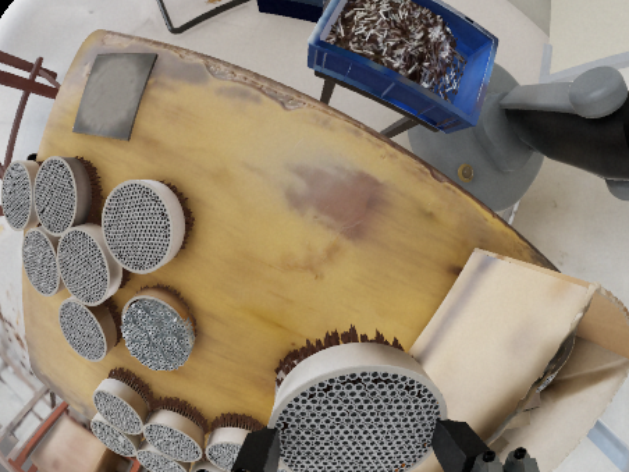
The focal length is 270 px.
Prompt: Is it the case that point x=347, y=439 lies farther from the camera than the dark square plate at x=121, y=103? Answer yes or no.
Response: No.

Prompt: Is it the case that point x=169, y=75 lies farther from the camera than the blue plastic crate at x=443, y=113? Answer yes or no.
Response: No.

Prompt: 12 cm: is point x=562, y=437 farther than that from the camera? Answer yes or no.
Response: Yes.

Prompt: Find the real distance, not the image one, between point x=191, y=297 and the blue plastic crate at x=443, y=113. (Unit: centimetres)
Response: 59.4 cm.

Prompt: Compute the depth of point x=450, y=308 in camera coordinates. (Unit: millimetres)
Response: 283 mm.

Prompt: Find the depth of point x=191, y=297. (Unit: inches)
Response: 11.3 in.

